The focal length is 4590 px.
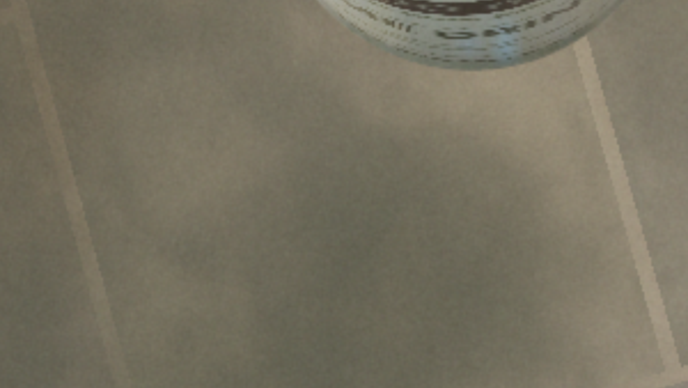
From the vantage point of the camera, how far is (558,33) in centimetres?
54.0

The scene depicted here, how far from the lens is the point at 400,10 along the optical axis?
502 mm

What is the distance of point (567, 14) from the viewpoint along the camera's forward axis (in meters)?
0.526

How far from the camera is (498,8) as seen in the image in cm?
49.6

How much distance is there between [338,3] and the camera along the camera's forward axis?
0.533 m
